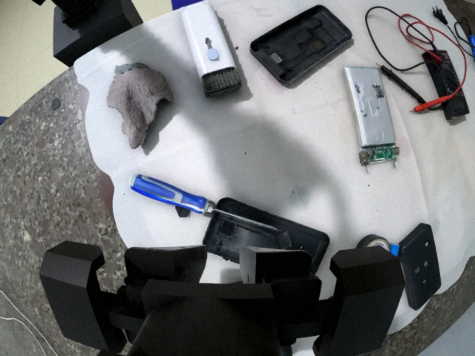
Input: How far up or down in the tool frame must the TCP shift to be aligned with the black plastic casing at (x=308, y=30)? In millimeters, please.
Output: up 251 millimetres
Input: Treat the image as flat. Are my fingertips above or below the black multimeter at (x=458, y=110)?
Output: below
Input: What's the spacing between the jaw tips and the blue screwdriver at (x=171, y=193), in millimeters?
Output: 90 millimetres
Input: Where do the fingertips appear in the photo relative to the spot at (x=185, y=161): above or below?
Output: below
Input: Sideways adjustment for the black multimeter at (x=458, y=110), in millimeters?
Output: right 391 millimetres
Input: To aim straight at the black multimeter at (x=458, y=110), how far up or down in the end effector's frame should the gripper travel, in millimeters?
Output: up 167 millimetres
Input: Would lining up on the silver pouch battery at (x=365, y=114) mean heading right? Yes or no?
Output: yes
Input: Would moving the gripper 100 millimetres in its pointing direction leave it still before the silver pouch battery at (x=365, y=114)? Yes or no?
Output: no
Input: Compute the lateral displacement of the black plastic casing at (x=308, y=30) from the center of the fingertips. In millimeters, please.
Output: right 109 millimetres
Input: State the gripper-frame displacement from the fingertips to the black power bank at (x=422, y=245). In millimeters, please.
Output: right 279 millimetres, down 45 millimetres and forward 59 millimetres
